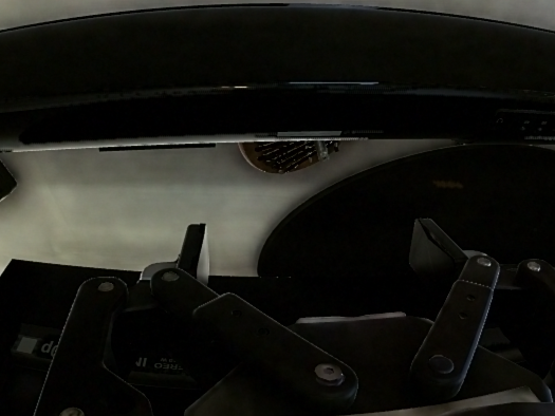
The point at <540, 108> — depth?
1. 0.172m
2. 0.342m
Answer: 1
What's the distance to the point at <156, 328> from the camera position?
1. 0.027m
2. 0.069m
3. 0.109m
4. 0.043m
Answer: 3
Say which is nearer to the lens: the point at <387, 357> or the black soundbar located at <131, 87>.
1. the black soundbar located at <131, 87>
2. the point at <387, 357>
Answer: 2
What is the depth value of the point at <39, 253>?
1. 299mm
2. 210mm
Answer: 1
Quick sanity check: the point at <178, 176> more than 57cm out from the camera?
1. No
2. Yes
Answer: 1
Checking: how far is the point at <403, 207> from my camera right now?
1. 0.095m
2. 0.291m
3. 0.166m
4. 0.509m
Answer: 2
